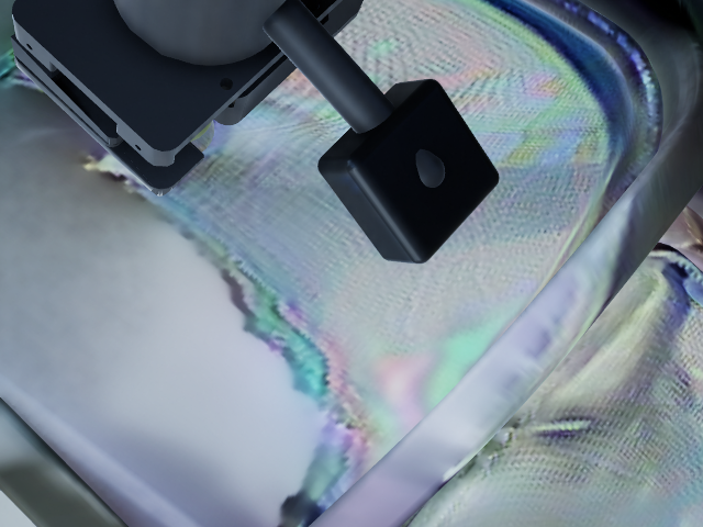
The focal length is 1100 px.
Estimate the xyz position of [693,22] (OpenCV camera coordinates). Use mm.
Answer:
(154, -108, 493)

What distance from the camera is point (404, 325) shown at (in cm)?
44.0

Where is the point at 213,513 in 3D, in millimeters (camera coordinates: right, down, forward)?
(-51, 93, 407)

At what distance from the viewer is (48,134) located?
43.2cm

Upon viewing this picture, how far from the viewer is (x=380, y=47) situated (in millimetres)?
473

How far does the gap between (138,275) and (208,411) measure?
5.9cm

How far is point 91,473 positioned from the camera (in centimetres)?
40.5

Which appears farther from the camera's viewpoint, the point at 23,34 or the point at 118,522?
the point at 118,522

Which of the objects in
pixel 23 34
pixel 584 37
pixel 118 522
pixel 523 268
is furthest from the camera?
pixel 584 37

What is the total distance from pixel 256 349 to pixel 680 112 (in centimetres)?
22.6

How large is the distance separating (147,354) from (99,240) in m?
0.048

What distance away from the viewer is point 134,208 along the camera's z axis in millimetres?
429

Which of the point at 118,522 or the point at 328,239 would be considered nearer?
the point at 118,522

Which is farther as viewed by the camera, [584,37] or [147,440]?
[584,37]

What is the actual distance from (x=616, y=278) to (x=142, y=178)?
0.216 metres

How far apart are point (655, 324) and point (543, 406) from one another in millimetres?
68

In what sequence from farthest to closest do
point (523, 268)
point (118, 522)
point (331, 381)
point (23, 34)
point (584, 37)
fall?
point (584, 37)
point (523, 268)
point (331, 381)
point (118, 522)
point (23, 34)

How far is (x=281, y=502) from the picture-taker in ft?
1.357

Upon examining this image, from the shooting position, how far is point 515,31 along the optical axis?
48.4 centimetres

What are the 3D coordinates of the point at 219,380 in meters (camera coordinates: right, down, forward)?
(-0.050, 0.045, 0.418)

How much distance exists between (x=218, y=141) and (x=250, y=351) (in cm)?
8.8

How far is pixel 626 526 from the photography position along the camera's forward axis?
476 mm

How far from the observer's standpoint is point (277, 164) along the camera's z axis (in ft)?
1.468
